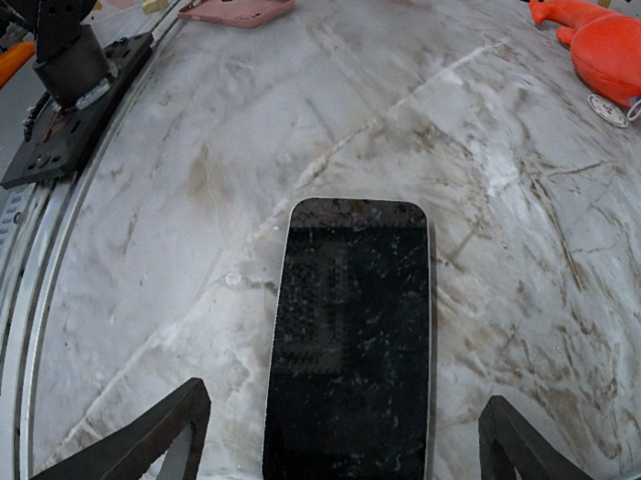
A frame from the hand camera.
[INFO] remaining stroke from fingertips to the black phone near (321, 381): 3.2cm
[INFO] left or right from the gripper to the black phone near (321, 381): Left
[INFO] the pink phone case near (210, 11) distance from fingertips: 43.9cm
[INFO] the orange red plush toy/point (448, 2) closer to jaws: The orange red plush toy
